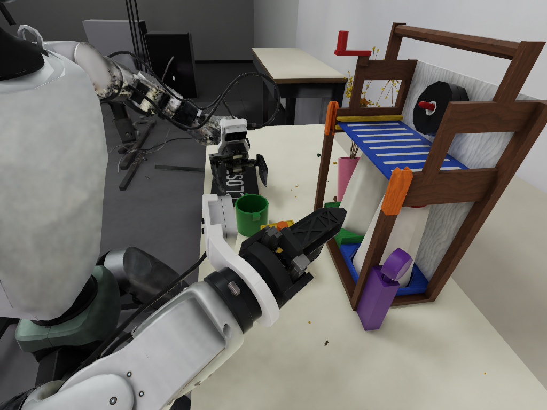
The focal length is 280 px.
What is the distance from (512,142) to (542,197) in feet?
1.729

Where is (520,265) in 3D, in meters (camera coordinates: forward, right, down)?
(0.455, 0.408, 0.100)

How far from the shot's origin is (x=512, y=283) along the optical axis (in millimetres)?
426

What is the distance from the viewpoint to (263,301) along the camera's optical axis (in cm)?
19.8

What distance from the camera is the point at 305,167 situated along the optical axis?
70.6 cm

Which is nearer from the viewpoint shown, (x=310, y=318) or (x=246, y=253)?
(x=246, y=253)

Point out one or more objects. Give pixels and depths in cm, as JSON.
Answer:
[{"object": "carrier", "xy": [459, 200], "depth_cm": 29.1}]

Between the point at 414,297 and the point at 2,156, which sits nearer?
the point at 2,156

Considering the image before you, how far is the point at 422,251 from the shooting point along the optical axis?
1.341 ft

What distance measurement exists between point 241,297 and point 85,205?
224 mm

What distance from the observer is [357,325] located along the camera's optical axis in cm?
36.3

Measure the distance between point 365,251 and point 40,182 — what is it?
0.379 metres

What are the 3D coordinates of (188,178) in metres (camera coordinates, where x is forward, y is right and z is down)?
(2.126, -0.658, -0.208)

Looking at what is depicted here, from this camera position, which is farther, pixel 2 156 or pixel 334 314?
pixel 334 314

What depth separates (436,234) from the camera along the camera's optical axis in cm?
37.7

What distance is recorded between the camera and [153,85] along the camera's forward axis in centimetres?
52.3

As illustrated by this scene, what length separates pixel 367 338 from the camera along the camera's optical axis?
13.80 inches

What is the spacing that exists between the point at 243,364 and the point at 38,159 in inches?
11.46
